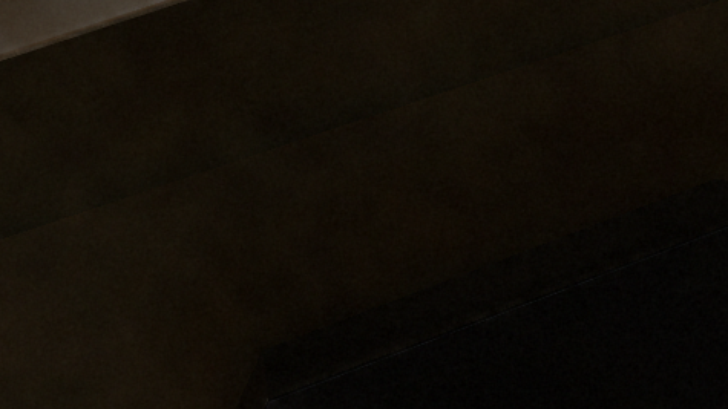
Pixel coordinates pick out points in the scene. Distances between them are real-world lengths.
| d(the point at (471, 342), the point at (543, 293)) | 2.9 in. |
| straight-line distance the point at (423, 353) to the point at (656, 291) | 7.8 in. |
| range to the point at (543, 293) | 39.9 in. |
